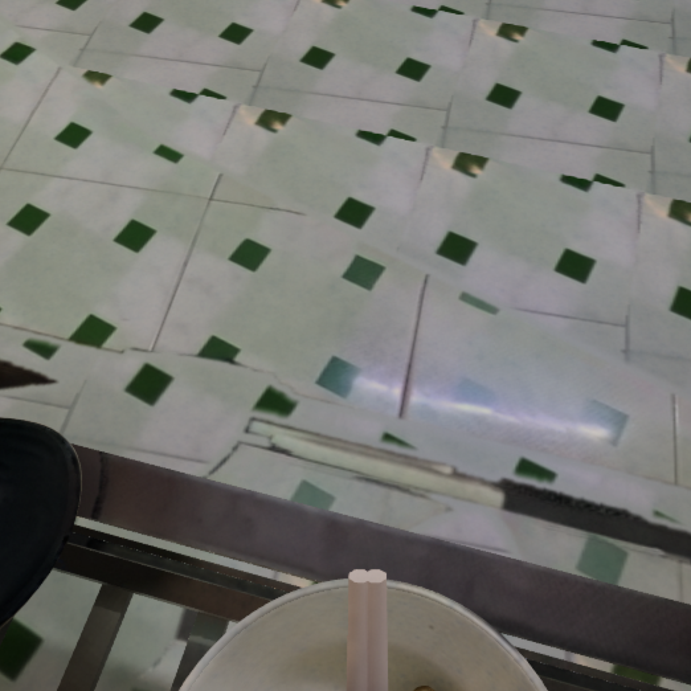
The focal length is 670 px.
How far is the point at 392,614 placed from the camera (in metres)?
0.213

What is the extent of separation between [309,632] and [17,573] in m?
0.112

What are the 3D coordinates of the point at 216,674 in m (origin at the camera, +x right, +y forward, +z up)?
(-0.038, 0.199, -0.097)

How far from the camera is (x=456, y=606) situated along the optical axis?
19.8 cm

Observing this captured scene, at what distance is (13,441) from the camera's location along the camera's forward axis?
270 millimetres

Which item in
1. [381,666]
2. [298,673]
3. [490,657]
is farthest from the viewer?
[298,673]

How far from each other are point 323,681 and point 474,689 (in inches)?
2.04

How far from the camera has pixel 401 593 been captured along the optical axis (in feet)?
0.665

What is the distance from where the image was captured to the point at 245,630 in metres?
0.199

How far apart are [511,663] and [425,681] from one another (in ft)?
0.146

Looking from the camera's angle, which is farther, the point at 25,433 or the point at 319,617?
the point at 25,433

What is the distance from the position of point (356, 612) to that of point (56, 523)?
8.09 inches

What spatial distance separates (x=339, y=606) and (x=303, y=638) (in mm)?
19

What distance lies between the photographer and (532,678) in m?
0.189

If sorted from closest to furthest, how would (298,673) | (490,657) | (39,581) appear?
(490,657), (298,673), (39,581)

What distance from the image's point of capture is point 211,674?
0.197 m

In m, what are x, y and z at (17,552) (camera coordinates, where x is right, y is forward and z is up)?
(-0.120, 0.251, -0.076)

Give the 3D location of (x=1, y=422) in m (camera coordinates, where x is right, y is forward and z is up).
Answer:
(-0.137, 0.273, -0.031)

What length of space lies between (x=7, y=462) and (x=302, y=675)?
0.458 ft

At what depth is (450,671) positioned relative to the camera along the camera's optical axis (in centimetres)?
21.8

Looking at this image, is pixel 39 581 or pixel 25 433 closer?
pixel 39 581

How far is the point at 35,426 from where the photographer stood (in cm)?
27.3
